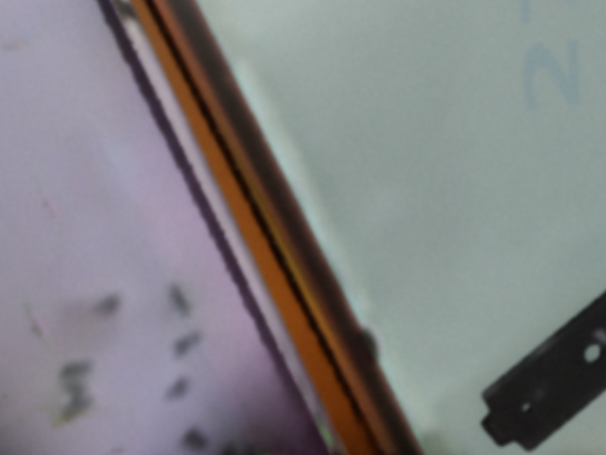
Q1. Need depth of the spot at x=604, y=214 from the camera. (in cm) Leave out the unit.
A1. 14.4

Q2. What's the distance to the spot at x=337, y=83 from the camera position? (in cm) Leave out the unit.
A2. 13.3

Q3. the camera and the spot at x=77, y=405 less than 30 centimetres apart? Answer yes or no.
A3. yes

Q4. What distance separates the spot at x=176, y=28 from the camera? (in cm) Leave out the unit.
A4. 12.8

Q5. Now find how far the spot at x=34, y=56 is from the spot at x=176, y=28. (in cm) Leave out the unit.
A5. 2.2

